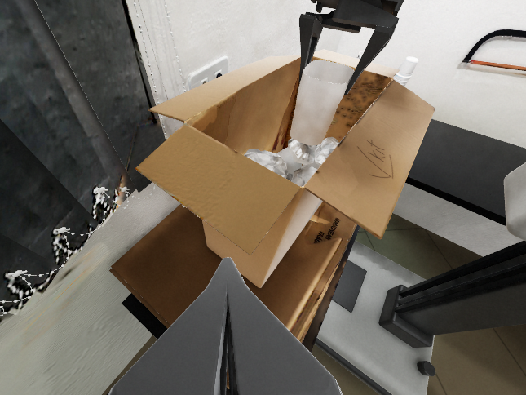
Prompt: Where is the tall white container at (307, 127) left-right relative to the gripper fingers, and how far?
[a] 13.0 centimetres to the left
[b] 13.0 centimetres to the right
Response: b

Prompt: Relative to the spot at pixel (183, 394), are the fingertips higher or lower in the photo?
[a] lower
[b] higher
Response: b

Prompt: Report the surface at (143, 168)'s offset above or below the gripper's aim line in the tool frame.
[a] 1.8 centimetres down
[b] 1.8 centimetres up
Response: b

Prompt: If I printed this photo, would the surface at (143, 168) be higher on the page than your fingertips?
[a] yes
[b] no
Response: a

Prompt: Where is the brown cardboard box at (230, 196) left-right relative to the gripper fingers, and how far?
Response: 0.3 centimetres to the right.

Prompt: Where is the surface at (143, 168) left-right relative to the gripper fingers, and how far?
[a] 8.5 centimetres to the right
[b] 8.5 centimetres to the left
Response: b

